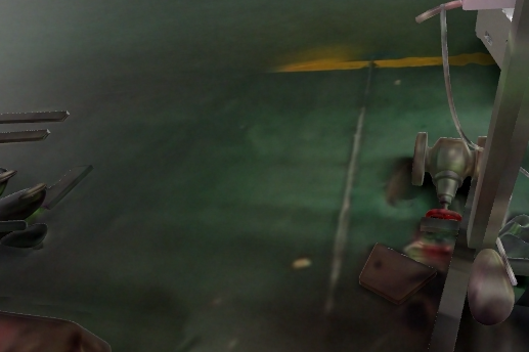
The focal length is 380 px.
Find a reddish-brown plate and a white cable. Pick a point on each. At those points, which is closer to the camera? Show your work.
Reddish-brown plate: pixel (402, 279), depth ~ 94.4 cm
White cable: pixel (450, 100), depth ~ 66.0 cm
Compare the depths: 66.0 < 94.4
Closer: white cable
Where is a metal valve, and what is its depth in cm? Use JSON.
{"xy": [436, 159], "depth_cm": 105.3}
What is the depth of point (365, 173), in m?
1.24
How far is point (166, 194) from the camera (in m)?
1.34
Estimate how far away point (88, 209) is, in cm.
135.9
